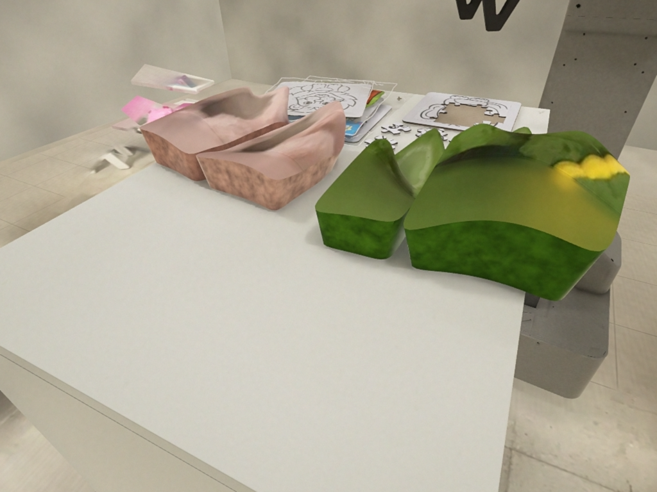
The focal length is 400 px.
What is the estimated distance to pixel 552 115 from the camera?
2.860 ft

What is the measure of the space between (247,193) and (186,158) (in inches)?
2.98

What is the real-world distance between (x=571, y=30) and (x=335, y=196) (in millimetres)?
779

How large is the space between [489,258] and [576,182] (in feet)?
0.23

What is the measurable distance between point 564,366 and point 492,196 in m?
1.07

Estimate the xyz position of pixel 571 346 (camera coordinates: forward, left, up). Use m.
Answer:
(1.067, -0.655, -0.273)

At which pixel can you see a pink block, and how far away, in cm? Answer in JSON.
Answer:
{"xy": [251, 177], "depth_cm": 34.0}

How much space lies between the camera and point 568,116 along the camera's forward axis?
0.86 m

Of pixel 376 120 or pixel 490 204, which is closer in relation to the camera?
pixel 490 204

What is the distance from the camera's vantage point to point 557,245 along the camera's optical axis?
23.0 centimetres

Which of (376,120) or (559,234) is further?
(376,120)

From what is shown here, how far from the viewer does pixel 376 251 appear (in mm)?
286

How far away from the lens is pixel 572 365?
3.528 ft

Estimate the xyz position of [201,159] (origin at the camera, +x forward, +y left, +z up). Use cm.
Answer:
(36.3, 11.6, 7.9)

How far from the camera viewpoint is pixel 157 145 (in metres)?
0.41

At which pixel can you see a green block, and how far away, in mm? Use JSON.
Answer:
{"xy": [532, 200], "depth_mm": 242}

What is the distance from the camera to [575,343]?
1075 millimetres

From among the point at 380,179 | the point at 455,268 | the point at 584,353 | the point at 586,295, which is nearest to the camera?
the point at 455,268

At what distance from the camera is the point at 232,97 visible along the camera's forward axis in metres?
0.43
